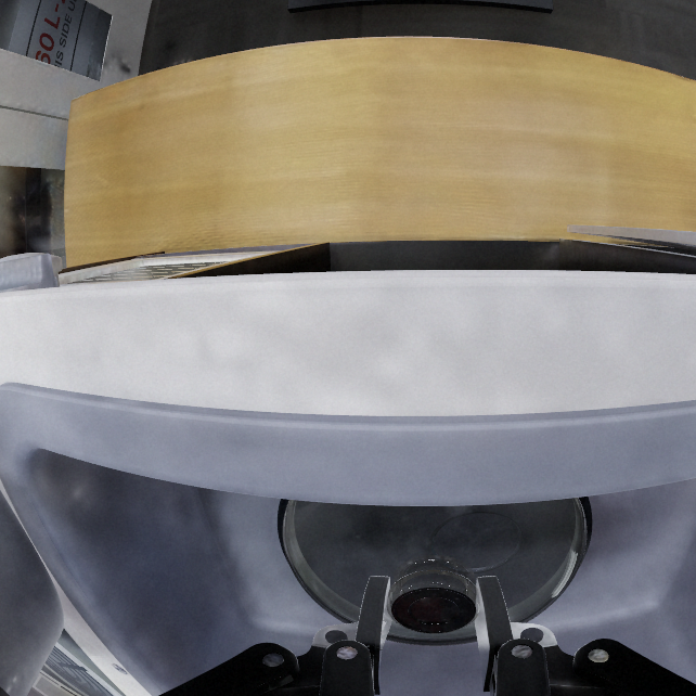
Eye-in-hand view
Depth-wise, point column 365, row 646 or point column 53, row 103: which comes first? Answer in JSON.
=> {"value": "point column 365, row 646"}
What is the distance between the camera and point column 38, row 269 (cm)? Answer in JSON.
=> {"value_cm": 13.3}
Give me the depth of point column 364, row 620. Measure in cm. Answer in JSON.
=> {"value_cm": 9.9}
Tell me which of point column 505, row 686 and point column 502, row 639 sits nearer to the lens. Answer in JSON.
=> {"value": "point column 505, row 686"}
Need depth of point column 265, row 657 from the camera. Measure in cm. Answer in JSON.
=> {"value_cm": 7.9}
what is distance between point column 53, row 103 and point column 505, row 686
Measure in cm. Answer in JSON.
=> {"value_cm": 107.6}
